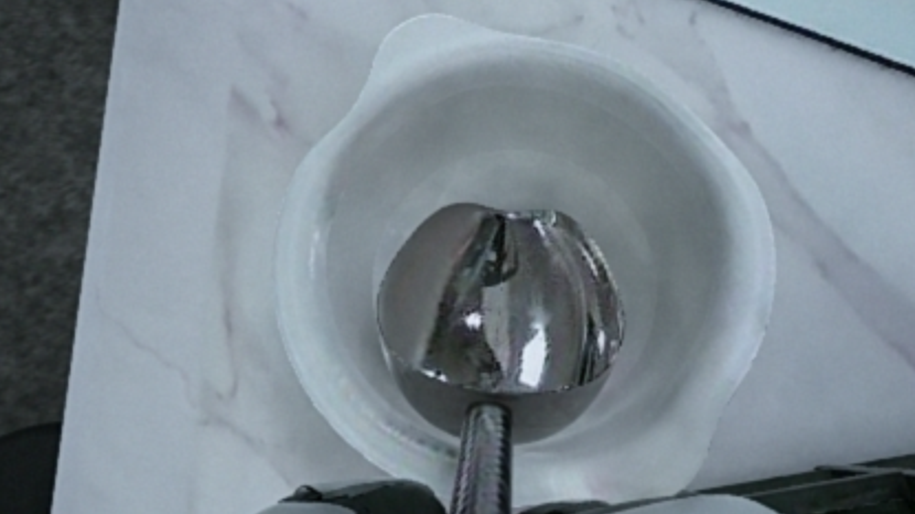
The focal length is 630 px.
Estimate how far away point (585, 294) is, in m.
0.315
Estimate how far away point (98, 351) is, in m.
0.400
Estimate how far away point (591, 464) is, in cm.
24.7
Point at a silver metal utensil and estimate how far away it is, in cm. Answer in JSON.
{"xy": [457, 329], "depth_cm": 31.4}
